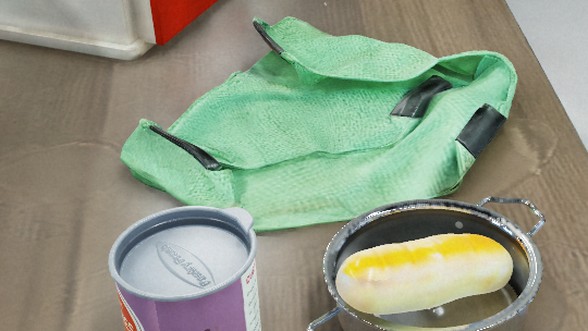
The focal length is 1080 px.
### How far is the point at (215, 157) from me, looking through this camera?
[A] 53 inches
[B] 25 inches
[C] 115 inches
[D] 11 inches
B

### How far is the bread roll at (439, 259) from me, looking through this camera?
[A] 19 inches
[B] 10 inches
A

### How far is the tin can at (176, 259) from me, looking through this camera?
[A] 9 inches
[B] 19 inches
B

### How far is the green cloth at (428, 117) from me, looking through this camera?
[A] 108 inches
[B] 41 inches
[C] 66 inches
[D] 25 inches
D

